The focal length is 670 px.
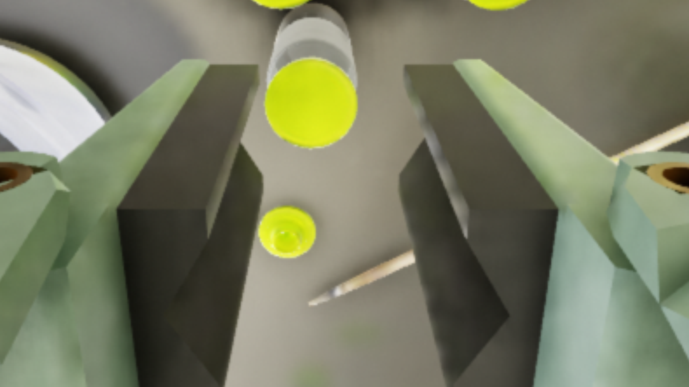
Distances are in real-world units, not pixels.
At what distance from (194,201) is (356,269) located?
14.8 cm

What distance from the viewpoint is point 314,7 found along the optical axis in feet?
0.526

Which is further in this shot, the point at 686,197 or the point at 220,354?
the point at 220,354

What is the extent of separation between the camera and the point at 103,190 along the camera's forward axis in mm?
57

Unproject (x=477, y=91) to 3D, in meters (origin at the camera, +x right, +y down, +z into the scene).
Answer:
(0.017, -0.013, 0.087)

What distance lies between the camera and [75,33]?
0.170 metres

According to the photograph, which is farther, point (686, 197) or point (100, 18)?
point (100, 18)

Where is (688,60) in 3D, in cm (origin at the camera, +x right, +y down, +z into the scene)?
(9.1, -3.5, 17.9)

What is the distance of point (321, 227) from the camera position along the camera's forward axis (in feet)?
0.645

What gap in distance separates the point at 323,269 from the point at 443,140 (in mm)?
135

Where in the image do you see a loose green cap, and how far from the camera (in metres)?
(288, 236), 0.195 metres

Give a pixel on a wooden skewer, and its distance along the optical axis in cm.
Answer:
(642, 147), 18.6 cm

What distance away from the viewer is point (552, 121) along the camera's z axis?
0.245ft

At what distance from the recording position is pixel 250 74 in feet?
0.313

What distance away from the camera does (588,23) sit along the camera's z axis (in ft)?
0.570

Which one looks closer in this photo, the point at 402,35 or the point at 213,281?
the point at 213,281

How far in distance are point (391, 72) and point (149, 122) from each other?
11.3 cm

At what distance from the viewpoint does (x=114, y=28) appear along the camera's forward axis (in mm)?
170

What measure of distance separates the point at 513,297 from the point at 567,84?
0.439 feet
